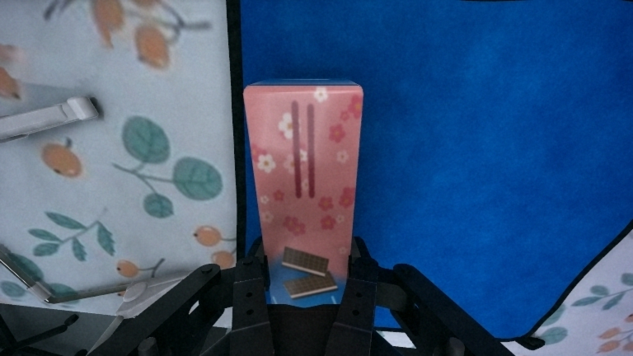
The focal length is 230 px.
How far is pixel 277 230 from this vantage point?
0.122 meters

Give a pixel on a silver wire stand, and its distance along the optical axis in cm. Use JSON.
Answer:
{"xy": [134, 300], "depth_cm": 19.1}

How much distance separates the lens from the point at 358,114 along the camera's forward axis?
0.096m

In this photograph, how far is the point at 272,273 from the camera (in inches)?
5.32

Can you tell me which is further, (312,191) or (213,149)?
(213,149)

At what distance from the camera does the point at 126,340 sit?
0.078 m

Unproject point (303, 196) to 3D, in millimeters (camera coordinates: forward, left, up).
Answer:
(113, 6, -9)

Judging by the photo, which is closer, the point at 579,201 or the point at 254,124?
the point at 254,124

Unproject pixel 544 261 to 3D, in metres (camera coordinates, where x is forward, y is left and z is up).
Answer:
(0.196, -0.191, -0.070)

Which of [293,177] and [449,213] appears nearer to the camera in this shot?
[293,177]

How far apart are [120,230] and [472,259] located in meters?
0.290

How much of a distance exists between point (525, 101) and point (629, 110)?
64mm

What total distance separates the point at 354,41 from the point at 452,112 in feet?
0.237

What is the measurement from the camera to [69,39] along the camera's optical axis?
132 millimetres

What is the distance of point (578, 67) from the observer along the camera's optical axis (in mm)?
132

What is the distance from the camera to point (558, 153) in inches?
6.06

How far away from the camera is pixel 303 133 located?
3.90 inches

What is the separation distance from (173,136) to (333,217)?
121 millimetres
